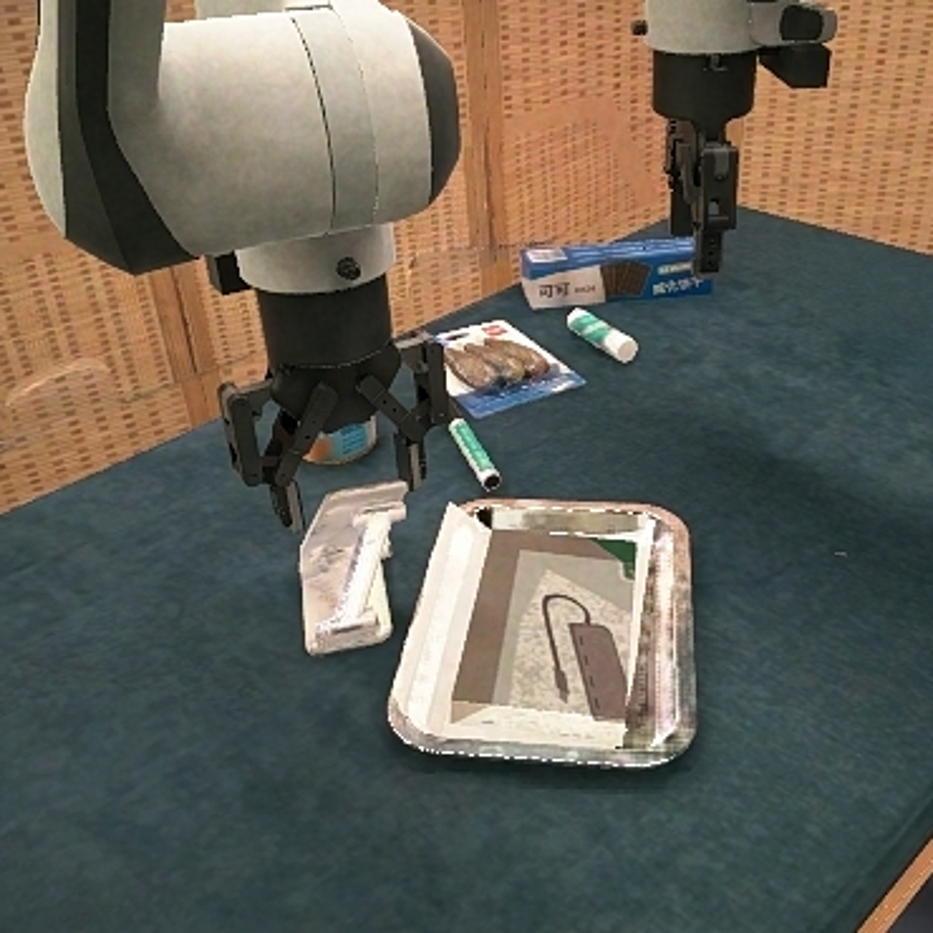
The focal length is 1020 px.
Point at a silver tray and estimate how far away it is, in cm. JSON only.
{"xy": [666, 659], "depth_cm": 65.6}
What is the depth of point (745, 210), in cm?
141.3
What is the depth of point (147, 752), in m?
0.615
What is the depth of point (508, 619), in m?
0.659
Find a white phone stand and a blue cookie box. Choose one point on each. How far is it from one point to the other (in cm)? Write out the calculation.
White phone stand: at (359, 520), depth: about 65.3 cm
Blue cookie box: at (561, 268), depth: about 113.1 cm
Difference in the image plane: about 27.9 cm
Depth difference = 113.1 - 65.3 = 47.8 cm
Straight-line distance = sqrt(difference in the image plane^2 + depth difference^2) = sqrt(27.9^2 + 47.8^2) = 55.3 cm
